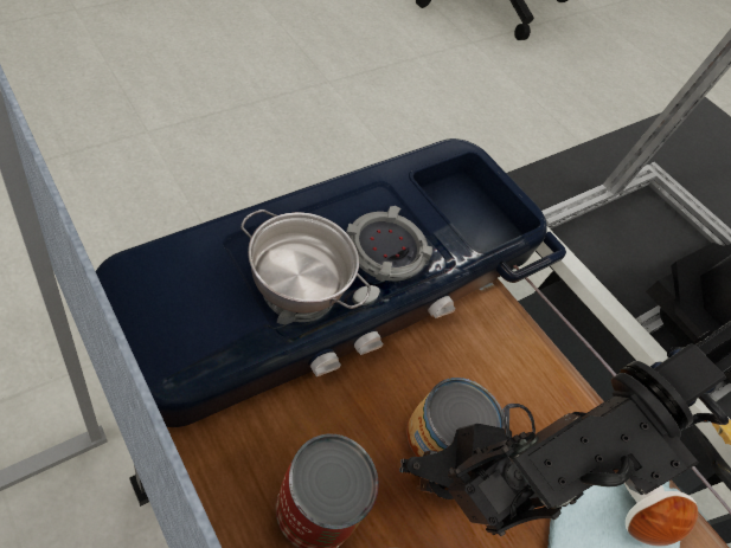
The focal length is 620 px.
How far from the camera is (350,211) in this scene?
25.91 inches

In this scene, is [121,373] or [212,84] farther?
[212,84]

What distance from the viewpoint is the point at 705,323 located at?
696 millimetres

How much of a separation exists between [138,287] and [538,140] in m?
1.67

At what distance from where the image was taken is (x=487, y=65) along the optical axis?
2.16 m

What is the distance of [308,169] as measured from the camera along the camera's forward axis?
1.70m

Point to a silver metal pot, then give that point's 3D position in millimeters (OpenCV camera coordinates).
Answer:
(320, 271), at (-44, -3, 590)

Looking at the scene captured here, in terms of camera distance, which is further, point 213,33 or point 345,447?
point 213,33

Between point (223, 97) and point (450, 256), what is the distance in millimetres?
1333

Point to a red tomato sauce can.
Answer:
(331,505)

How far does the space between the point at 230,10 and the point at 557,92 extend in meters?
1.12

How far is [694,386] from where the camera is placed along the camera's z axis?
38.4 cm

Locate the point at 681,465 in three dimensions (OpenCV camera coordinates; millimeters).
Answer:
(170, 104, 376)

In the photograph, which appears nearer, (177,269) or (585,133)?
(177,269)

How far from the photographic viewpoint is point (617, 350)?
53.94 inches

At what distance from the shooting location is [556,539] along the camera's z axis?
557 mm

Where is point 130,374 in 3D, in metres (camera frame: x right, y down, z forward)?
(-0.138, 0.059, 0.353)

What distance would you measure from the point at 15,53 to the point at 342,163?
102.0 cm

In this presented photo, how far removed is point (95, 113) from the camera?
64.12 inches
